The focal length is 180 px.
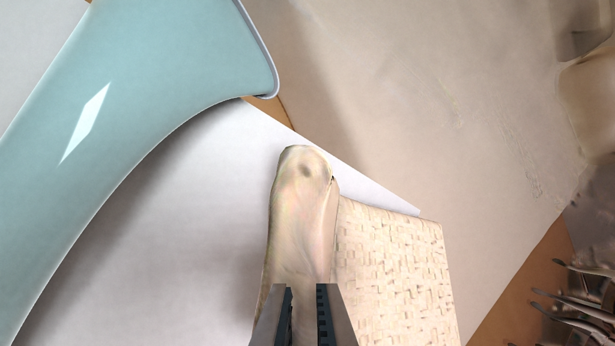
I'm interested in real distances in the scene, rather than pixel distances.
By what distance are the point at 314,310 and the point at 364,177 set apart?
0.543ft

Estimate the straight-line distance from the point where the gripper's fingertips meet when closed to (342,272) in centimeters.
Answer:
7.2

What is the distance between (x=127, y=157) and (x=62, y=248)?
0.055 m

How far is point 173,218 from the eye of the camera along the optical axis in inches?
5.70

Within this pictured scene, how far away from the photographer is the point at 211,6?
121 millimetres

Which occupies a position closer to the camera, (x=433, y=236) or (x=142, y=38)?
(x=142, y=38)

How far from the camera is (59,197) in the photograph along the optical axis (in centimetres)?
8.2

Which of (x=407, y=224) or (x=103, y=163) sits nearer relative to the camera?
(x=103, y=163)

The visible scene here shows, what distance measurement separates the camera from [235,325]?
0.158 m

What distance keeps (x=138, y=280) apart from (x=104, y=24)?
0.163 metres

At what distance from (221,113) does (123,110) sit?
0.247 ft

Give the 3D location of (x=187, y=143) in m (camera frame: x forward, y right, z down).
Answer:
(0.150, -0.101, -0.025)

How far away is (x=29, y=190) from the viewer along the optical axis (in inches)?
3.02

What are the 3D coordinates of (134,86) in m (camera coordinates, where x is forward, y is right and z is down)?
(0.092, -0.088, -0.044)

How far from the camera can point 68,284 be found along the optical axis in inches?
4.81

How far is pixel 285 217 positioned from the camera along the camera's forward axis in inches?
3.89

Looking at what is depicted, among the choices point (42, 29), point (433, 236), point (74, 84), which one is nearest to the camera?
point (74, 84)

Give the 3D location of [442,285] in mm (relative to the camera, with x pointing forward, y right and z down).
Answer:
(194, 146, 121)

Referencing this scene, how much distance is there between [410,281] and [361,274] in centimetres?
6.4

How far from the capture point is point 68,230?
0.296 ft

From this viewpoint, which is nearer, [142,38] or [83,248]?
[142,38]

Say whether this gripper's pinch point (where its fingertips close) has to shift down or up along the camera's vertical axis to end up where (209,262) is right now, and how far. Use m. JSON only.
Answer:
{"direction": "down", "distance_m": 0.018}

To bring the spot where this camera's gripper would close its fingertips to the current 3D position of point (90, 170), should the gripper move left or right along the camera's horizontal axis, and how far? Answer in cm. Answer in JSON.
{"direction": "left", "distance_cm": 10.5}

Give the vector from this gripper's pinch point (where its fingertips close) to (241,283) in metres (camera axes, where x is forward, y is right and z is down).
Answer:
(0.087, -0.058, 0.041)

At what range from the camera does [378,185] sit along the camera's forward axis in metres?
0.222

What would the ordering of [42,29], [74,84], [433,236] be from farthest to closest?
1. [433,236]
2. [42,29]
3. [74,84]
